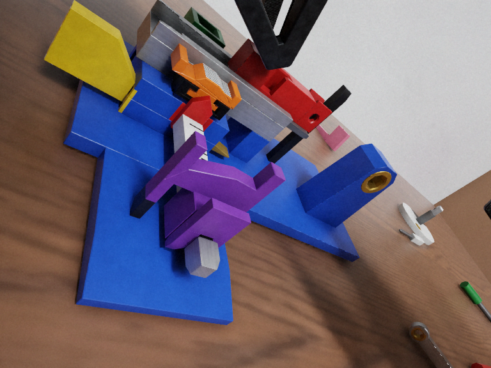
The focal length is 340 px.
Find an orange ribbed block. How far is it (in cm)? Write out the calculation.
Pixel: (193, 75)
Endpoints: (171, 60), (235, 105)
Apparent size = sqrt((235 - 171)**2 + (105 - 60)**2) = 78 px
True size ~ 4.3 cm
Distance = focal length * true size / apparent size = 340 * 4.3 / 78 = 18.7 cm
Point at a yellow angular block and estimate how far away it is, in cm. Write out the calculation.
Pixel: (110, 71)
Endpoints: (83, 80), (113, 26)
Apparent size = sqrt((113 - 83)**2 + (80 - 26)**2) = 62 px
True size ~ 3.1 cm
Distance = focal length * true size / apparent size = 340 * 3.1 / 62 = 17.0 cm
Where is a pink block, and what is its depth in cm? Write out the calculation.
Pixel: (330, 139)
Endpoints: (324, 140), (339, 125)
Apparent size = sqrt((339 - 324)**2 + (140 - 125)**2) = 21 px
True size ~ 3.2 cm
Distance = focal length * true size / apparent size = 340 * 3.2 / 21 = 51.8 cm
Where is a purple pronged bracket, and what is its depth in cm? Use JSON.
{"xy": [227, 217], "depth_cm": 13.0}
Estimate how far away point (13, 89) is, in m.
0.155
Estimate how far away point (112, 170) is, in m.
0.152
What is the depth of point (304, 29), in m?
0.174
